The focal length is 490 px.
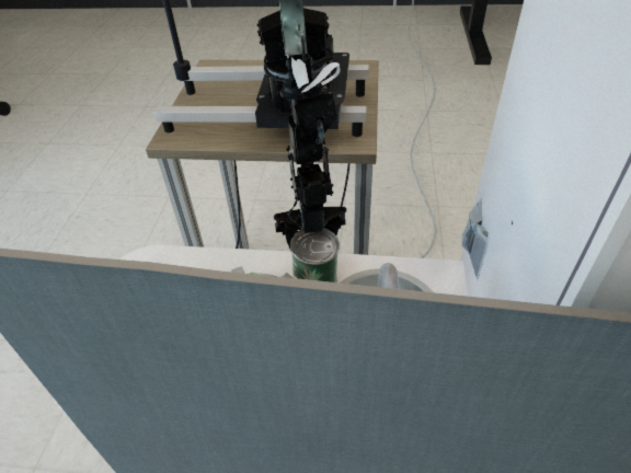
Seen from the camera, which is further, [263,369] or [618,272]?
[263,369]

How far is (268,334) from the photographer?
0.386 m

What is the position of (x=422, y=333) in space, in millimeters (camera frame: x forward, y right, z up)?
(357, 77, -70)

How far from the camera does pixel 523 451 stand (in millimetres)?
464

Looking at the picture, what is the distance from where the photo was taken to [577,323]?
0.325 meters

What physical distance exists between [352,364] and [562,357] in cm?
15.5

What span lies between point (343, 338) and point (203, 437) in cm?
27.2

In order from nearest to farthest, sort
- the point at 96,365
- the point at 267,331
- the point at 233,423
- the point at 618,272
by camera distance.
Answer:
the point at 618,272
the point at 267,331
the point at 96,365
the point at 233,423

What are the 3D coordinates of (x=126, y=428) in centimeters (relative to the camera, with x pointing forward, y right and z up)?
(56.5, -21.9, -22.2)

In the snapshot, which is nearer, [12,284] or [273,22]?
[12,284]

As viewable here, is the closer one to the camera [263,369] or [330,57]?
[263,369]

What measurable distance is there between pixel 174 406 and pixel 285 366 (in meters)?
0.163

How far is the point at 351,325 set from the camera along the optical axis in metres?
0.363

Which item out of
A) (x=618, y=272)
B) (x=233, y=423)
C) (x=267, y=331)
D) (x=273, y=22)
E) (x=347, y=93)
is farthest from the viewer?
(x=347, y=93)

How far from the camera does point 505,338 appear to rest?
1.140ft

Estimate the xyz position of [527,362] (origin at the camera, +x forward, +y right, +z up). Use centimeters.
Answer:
(36.4, 15.6, -9.3)

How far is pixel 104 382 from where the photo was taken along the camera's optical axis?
48.9 centimetres

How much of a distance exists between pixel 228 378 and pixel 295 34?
1.182 feet

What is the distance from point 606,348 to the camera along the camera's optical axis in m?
0.339

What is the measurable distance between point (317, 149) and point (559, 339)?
0.355 meters

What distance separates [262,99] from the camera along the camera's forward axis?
2.673 feet

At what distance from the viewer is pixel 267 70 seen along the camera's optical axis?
75.8 centimetres

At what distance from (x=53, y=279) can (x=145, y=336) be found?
8.7 cm
